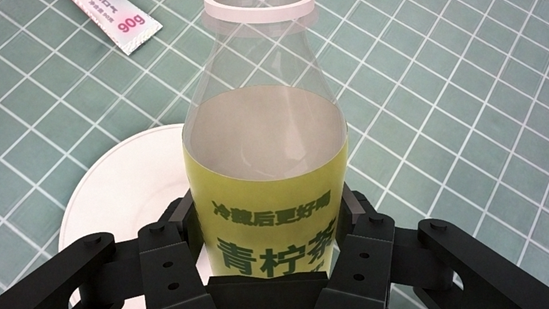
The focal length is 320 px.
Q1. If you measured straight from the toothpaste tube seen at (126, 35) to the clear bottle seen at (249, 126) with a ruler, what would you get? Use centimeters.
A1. roughly 33.5 cm

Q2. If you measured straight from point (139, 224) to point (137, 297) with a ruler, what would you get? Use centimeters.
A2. roughly 6.3 cm

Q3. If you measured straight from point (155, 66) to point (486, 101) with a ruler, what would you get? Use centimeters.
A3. roughly 37.6 cm

